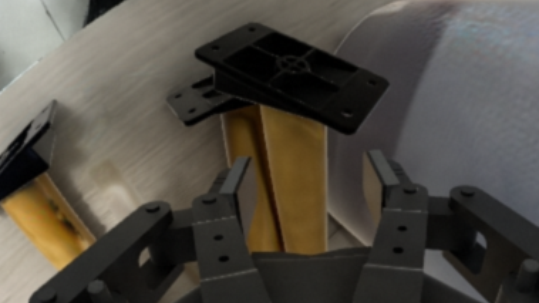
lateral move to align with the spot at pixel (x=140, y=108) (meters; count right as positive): -0.099
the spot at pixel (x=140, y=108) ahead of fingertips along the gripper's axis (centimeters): 4.9
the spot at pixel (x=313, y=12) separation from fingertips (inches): 5.3
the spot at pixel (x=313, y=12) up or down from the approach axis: up
